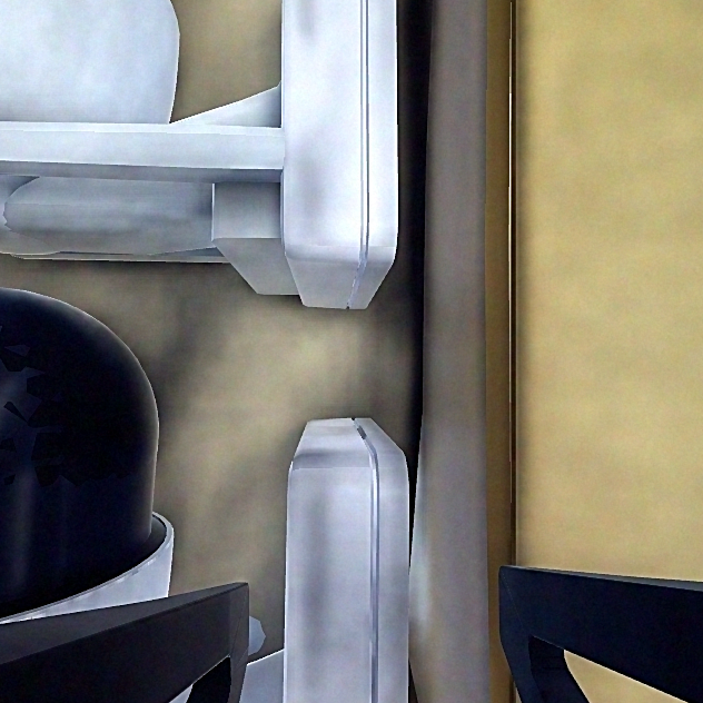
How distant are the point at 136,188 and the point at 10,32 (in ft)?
0.151

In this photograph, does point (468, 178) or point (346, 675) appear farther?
point (468, 178)

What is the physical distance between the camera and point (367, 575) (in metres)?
0.108

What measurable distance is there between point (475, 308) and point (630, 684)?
0.308 feet

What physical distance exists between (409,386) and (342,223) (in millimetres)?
115

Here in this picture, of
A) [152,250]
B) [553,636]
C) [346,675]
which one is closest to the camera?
[553,636]

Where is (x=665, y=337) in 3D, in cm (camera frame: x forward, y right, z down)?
(11.0, 7.3, -0.3)

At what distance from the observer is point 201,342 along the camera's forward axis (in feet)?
0.697

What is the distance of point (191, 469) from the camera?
213 mm

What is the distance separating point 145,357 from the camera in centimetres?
21.1

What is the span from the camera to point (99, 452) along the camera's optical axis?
0.133 m

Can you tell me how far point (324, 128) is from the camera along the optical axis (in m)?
0.113

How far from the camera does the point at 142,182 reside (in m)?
0.141

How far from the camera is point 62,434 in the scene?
0.125 meters

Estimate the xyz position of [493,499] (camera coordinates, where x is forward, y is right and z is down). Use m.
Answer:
(0.115, 0.034, 0.036)

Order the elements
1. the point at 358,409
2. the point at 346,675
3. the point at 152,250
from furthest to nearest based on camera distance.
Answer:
the point at 358,409
the point at 152,250
the point at 346,675

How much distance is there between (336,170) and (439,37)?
117 mm

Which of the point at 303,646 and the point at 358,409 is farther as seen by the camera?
the point at 358,409

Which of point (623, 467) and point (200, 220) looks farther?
point (200, 220)

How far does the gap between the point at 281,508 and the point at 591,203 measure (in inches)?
6.70

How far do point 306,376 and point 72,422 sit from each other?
0.102 m

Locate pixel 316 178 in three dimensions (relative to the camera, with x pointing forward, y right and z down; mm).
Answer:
(112, -9, -42)

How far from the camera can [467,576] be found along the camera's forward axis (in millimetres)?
134
